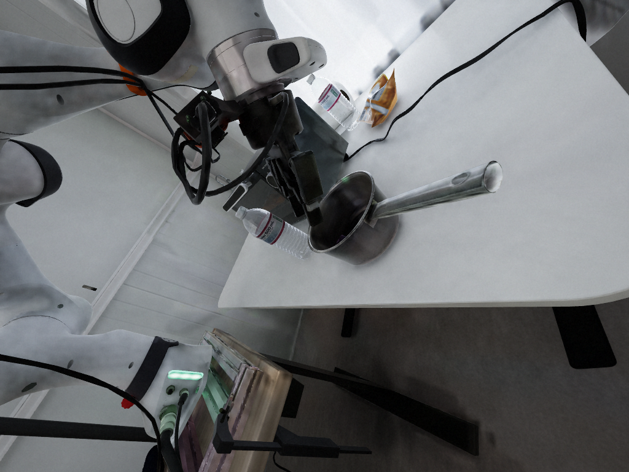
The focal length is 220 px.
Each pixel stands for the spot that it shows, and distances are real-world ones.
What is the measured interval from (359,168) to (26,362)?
63.7 centimetres

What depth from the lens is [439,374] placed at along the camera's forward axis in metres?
0.845

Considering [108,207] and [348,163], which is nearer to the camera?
[348,163]

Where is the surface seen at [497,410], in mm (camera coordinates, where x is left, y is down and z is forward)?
(-573, 546, 681)

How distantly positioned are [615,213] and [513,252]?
0.068m

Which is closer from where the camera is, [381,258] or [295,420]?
[381,258]

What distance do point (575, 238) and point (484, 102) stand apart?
9.96 inches

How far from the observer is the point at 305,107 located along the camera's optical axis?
54.6 centimetres

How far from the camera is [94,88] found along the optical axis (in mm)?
321

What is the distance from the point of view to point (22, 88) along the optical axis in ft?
0.647

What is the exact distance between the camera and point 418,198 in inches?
8.11

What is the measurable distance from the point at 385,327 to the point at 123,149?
1845 mm

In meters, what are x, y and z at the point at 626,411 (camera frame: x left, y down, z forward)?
(-0.744, 0.418, 0.519)

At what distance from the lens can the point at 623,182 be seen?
0.176 metres

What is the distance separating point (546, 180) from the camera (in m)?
0.218

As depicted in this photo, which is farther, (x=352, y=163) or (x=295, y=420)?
(x=295, y=420)

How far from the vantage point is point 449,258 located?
0.848 feet
